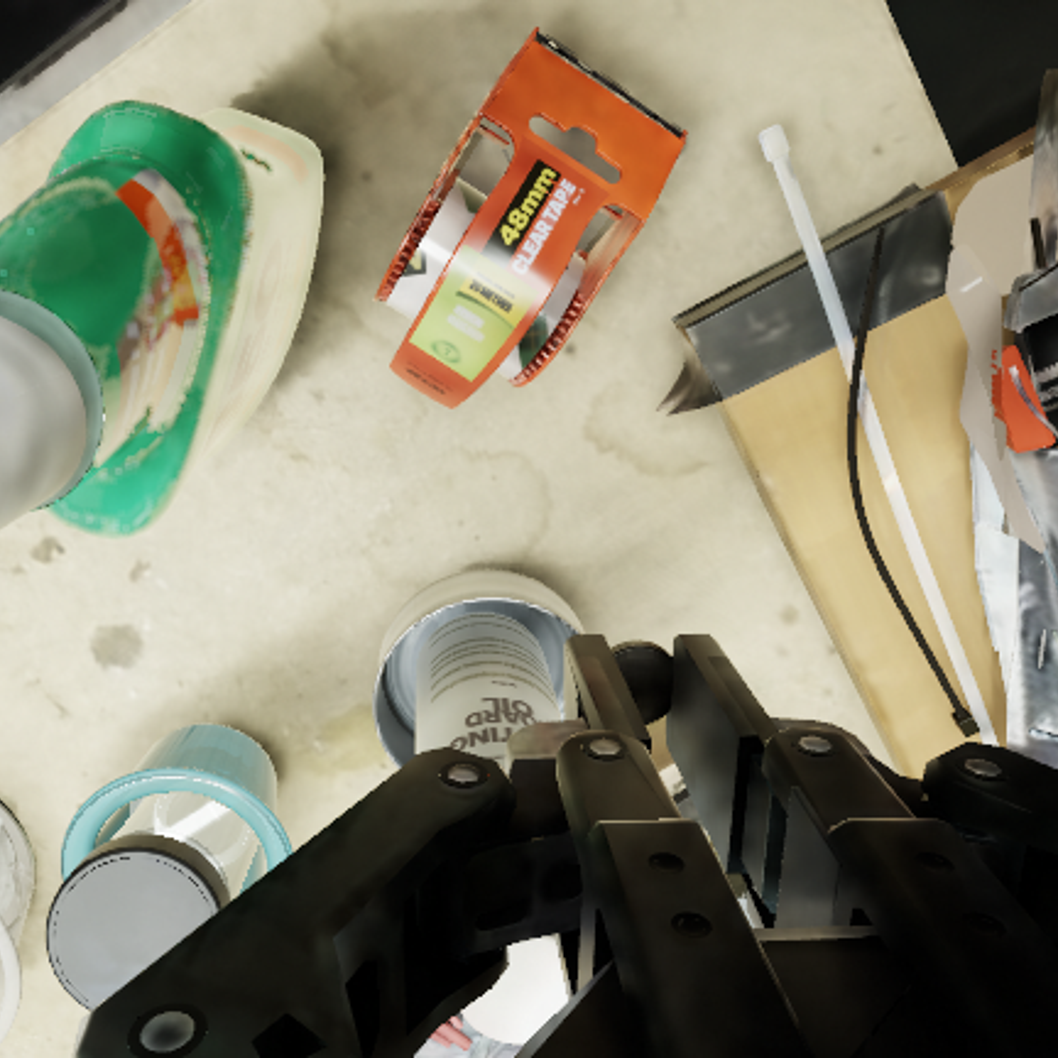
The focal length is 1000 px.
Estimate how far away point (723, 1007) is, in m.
0.078
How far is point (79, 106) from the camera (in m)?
0.332
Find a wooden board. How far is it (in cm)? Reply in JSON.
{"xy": [784, 348], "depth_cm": 34.3}
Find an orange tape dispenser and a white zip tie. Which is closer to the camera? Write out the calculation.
Orange tape dispenser: pixel (574, 165), depth: about 28.9 cm
White zip tie: pixel (988, 738), depth: about 38.7 cm
Depths: 28.9 < 38.7
Answer: orange tape dispenser
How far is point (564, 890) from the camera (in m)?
0.122
